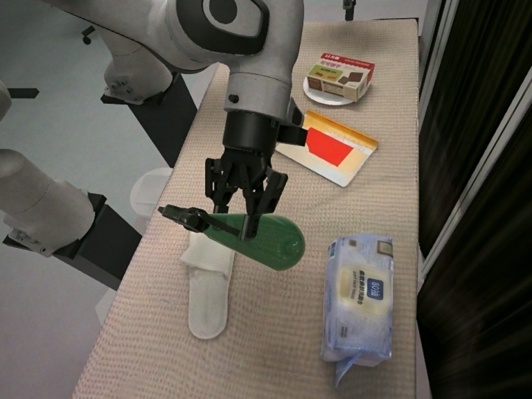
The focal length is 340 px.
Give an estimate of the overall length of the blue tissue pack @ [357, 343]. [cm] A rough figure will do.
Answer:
21
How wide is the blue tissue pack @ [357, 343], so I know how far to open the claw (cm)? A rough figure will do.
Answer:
11
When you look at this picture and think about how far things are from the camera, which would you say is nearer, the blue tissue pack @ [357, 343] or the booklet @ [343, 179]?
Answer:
blue tissue pack
